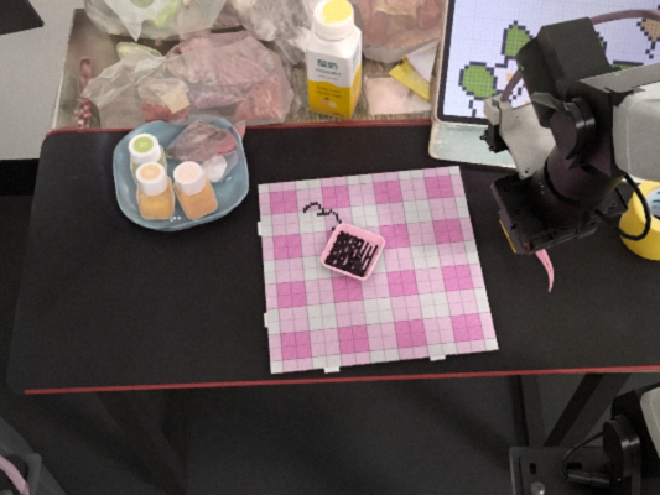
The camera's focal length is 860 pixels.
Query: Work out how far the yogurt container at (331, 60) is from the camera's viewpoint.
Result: Around 873 millimeters.
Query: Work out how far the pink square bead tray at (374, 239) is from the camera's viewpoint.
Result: Around 852 millimeters.
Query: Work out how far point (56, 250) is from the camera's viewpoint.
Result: Around 867 millimeters.
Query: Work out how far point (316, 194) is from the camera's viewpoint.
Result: Around 890 millimeters.
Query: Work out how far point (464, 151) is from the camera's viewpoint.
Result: Around 912 millimeters.
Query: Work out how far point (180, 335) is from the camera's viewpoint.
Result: Around 816 millimeters.
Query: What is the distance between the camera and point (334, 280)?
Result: Around 838 millimeters.
